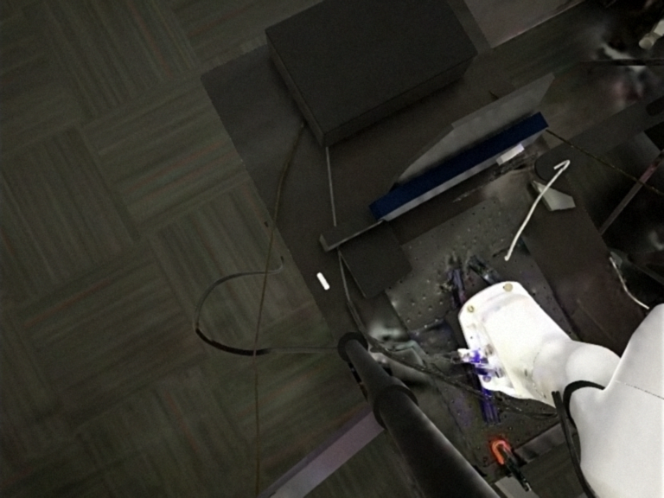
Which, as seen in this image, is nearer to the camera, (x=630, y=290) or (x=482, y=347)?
(x=482, y=347)

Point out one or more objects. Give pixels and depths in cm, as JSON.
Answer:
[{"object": "light grey wedge", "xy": [558, 199], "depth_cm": 89.3}, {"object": "small dark box", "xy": [380, 267], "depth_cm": 82.9}, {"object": "long blue panel", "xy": [430, 175], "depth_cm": 71.5}]

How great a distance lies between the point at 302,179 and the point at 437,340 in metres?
0.428

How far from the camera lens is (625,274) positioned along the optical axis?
1.471 meters

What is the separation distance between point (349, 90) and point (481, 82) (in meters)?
0.315

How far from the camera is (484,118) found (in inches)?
22.81

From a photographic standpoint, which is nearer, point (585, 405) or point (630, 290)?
point (585, 405)

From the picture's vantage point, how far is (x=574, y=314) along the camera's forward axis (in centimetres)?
88.3

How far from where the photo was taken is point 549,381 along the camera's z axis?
2.067ft

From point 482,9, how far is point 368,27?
3.528 ft

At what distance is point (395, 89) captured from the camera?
0.822 meters

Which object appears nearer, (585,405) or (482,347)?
(585,405)

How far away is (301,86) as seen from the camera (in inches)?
32.07

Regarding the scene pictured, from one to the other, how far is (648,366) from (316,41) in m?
0.743

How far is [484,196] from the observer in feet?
2.955

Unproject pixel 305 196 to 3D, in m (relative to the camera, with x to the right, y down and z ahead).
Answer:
(-0.055, -0.108, 0.885)

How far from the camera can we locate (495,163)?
909 millimetres

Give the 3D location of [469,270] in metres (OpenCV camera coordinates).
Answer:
(0.282, 0.043, 0.874)
